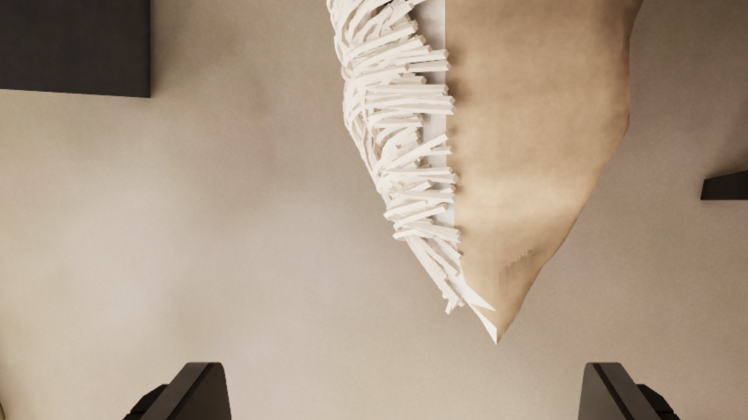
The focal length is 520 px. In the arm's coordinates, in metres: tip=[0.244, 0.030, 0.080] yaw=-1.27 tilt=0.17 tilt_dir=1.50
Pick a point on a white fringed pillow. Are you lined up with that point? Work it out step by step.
White fringed pillow: pixel (524, 68)
Where the gripper would land: (454, 257)
Error right in the image ≈ 0.028 m
Error up in the image ≈ 0.083 m
Image right, in the arm's axes = (cos(yaw), sin(yaw)) = (cos(-1.27), sin(-1.27)) = (0.296, -0.955)
Image up, in the arm's axes = (-sin(yaw), cos(yaw)) = (0.955, 0.296)
Move = error right * image right + error up * image up = 0.028 * (0.296, -0.955) + 0.083 * (0.955, 0.296) = (0.088, -0.002) m
Goal = tip + move = (0.244, 0.030) + (0.088, -0.002) = (0.332, 0.028) m
Length of the move = sqrt(0.088^2 + (-0.002)^2) = 0.088 m
Lined up (within 0.02 m)? 0.088 >= 0.02, so no
